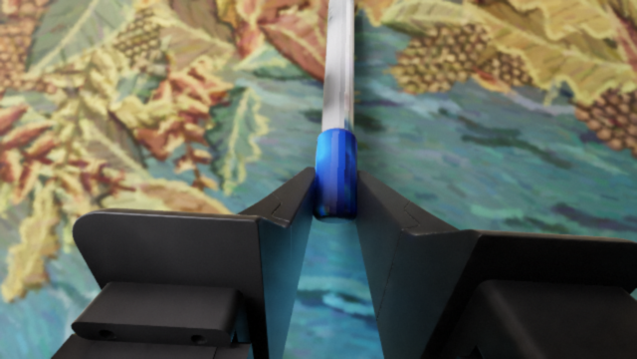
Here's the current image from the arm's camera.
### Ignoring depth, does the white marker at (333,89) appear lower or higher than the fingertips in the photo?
higher

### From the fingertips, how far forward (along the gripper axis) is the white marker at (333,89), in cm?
1.9

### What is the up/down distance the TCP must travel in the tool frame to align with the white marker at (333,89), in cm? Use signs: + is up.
3.5

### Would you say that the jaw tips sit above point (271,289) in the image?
yes

